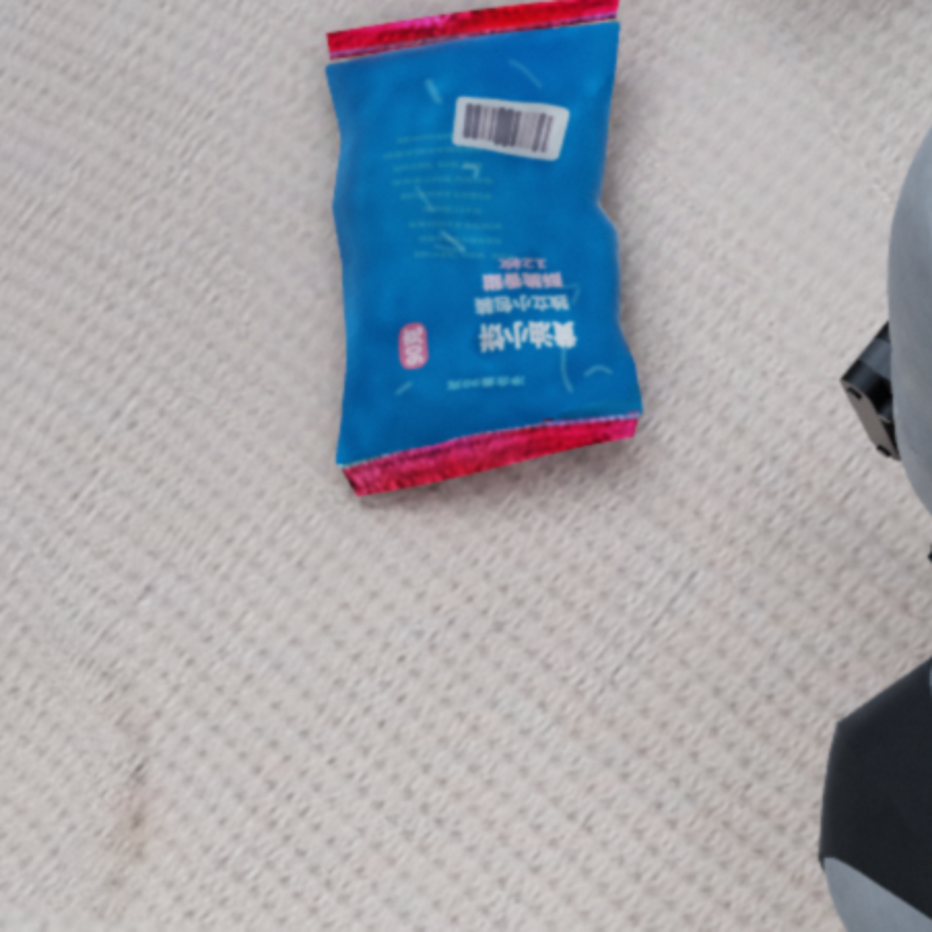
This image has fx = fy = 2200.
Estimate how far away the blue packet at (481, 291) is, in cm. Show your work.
Real size ≈ 18.6 cm
Edges: (466, 10), (491, 467)
Size in pixels = √((491 − 466)² + (467 − 10)²) = 458 px
Depth = focal length × real size / size in pixels = 2200 × 18.6 / 458 = 89.3 cm
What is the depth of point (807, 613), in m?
0.806
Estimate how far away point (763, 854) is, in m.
0.787
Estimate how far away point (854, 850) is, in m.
0.435
